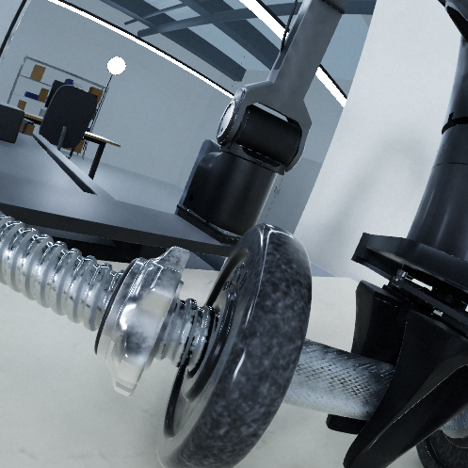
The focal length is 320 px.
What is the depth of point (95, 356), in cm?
14.3
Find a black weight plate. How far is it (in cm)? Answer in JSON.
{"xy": [198, 413], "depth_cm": 6.5}
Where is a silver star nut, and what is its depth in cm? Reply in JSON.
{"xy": [124, 333], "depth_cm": 8.3}
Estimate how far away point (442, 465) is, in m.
0.102
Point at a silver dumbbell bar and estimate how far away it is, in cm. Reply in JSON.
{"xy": [19, 267], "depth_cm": 9.5}
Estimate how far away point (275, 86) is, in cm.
32.7
